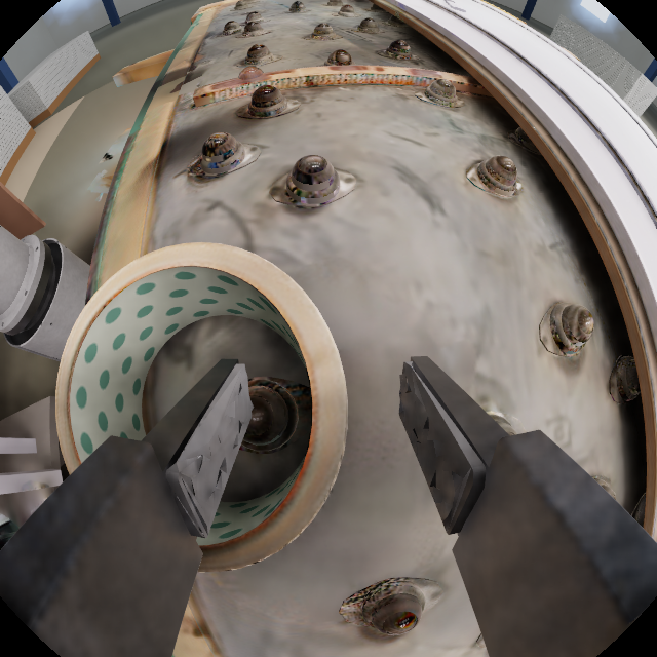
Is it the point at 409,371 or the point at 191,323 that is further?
the point at 191,323

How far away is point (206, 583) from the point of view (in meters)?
0.084

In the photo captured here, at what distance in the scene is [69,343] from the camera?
6.8cm

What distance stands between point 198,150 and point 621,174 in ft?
0.921

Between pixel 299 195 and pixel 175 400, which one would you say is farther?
pixel 299 195

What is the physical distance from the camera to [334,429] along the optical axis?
2.54 inches

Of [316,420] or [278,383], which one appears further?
[278,383]

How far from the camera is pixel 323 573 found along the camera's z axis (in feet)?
0.292

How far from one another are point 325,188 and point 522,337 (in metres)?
0.118

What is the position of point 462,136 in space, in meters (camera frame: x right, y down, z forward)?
(0.094, -0.134, 0.158)

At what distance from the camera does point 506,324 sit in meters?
0.120

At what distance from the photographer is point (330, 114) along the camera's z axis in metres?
0.159

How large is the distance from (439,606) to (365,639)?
0.037m

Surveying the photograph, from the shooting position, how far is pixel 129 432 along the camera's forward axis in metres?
0.091

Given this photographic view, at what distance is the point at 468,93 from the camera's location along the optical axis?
18.1cm

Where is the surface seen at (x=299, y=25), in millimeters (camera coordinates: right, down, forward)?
(-38, -394, 231)

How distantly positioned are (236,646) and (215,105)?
33.5 cm
